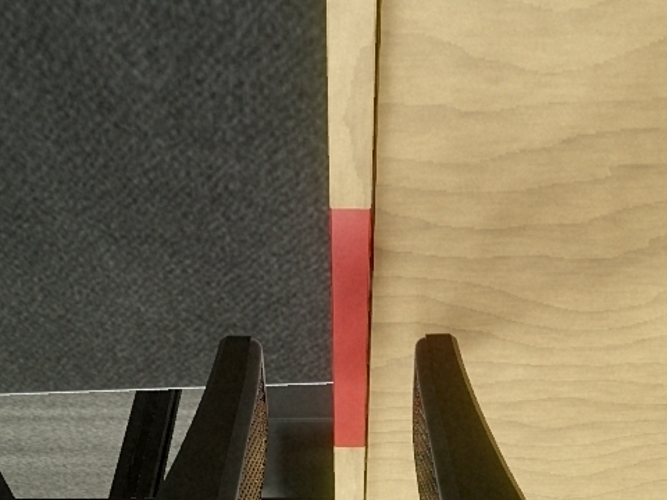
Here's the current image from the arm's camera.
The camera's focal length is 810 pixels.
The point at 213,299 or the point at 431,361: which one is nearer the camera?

Going with the point at 431,361.

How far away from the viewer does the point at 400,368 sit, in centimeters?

Roughly 15.1cm from the viewpoint.

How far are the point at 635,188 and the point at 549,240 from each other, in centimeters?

Best guess: 1.5cm.

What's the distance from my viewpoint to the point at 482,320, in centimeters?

It's roughly 14.1cm from the lens.

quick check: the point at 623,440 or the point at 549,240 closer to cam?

Pretty sure it's the point at 549,240.

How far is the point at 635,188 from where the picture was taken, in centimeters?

The camera is 12.1cm from the point at 635,188.

